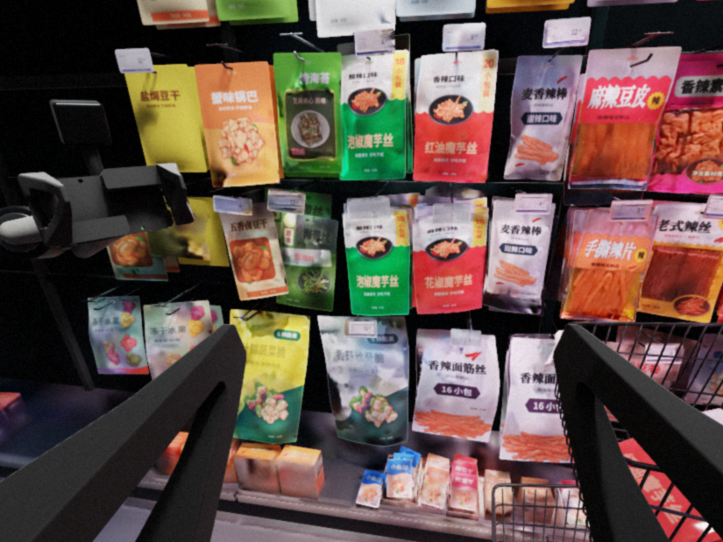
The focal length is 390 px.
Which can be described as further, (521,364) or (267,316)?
(267,316)

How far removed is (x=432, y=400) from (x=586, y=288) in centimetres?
52.9

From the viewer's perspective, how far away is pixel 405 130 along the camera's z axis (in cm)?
87.4

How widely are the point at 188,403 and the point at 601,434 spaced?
96mm

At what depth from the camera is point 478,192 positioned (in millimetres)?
1108

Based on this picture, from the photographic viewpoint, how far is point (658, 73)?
771 mm

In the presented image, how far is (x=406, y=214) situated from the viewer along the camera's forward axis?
3.067 feet

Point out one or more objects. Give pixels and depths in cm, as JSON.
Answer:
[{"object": "orange snack bag", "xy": [228, 131], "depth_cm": 94.0}, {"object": "green snack bag", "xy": [380, 277], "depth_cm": 99.5}]

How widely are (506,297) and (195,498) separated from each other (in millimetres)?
989

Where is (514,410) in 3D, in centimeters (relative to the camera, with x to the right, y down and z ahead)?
(43.0, 39.1, 102.1)

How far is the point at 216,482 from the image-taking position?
94 millimetres

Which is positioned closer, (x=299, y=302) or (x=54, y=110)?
(x=54, y=110)

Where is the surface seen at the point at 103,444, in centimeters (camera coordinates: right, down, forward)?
(-4.1, 2.8, 6.4)

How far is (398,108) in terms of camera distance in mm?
863

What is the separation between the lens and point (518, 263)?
939mm

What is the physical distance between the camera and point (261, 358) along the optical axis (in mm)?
1181

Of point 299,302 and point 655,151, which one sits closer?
point 655,151

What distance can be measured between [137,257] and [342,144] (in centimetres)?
69.7
